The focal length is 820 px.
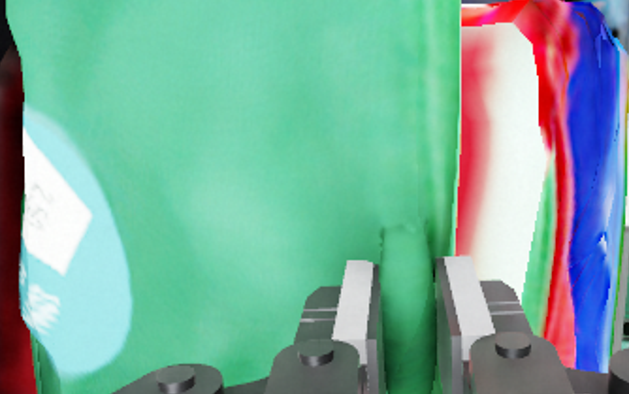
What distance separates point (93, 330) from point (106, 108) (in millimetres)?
58

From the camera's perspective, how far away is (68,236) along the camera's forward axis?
20.9 cm

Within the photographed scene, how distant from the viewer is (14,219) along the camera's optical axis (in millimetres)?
468

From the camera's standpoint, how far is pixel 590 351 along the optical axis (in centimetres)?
32.9

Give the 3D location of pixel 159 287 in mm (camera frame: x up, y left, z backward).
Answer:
(-21, 36, -197)

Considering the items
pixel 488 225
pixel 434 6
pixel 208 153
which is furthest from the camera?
pixel 488 225

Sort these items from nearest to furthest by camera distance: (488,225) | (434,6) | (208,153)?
(434,6) → (208,153) → (488,225)

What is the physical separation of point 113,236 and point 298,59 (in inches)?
2.75

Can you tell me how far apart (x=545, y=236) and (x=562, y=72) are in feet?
0.196

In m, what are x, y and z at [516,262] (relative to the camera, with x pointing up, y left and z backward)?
(-0.023, -0.069, -0.276)

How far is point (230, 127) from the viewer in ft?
0.567

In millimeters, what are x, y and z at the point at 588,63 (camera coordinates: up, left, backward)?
(51, -105, -307)

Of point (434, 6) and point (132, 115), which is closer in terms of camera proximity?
point (434, 6)

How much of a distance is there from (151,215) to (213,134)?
0.093ft

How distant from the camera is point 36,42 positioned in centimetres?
20.3

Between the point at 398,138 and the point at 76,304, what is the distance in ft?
0.349

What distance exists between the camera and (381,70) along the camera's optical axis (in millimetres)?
148

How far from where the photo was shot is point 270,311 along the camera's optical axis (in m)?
0.180

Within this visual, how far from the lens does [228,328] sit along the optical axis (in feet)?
0.619

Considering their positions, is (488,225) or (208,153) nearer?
(208,153)

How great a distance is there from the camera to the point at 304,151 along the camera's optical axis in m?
0.163

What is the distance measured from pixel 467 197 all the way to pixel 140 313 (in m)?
0.135
